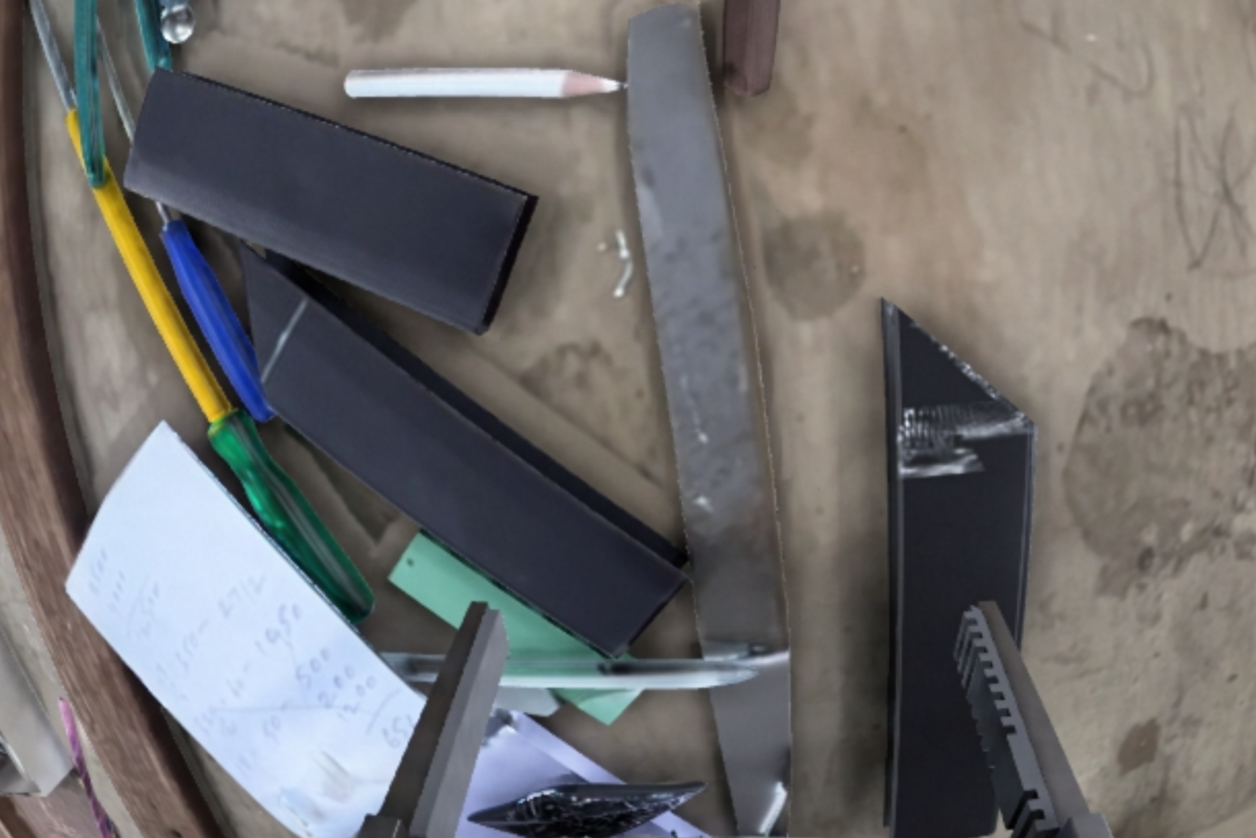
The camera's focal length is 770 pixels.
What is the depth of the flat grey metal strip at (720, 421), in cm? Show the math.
Real size ≈ 2.6 cm
Opposite edges: (671, 428), (765, 415)
Size in pixels = √((765 − 671)² + (428 − 415)²) = 95 px
Distance = focal length × real size ÷ size in pixels = 770 × 2.6 ÷ 95 = 21.1 cm
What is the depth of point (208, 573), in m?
0.20
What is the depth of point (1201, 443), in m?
0.22
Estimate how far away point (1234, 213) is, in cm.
20.3
